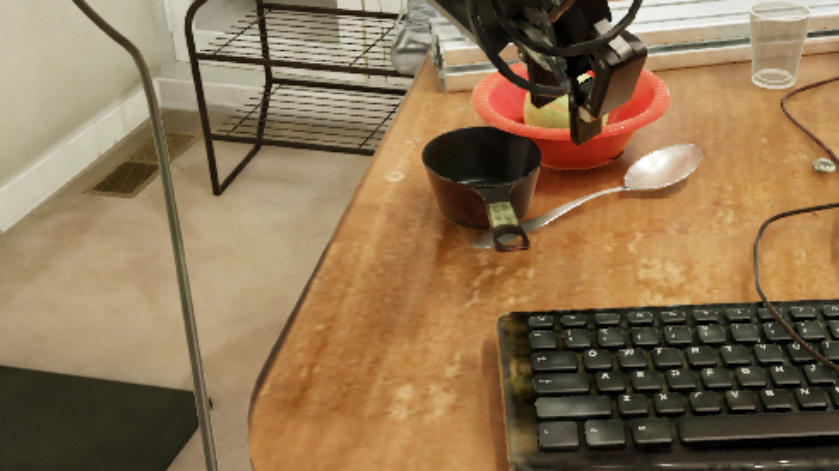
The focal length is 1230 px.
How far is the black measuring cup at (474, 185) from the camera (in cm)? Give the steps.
True size ≈ 7.1 cm
Edge pixels: (428, 180), (532, 193)
Size in pixels = √((532 − 428)² + (193 − 180)²) = 105 px
Distance = focal length × true size ÷ size in pixels = 1230 × 7.1 ÷ 105 = 83.2 cm
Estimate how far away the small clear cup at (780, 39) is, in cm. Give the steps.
True size ≈ 7.7 cm
Edge pixels: (780, 0), (780, 88)
Size in pixels = 88 − 0 = 88 px
Distance = focal length × true size ÷ size in pixels = 1230 × 7.7 ÷ 88 = 107.6 cm
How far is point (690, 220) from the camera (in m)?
0.852
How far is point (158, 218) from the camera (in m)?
2.467
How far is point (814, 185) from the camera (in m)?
0.895
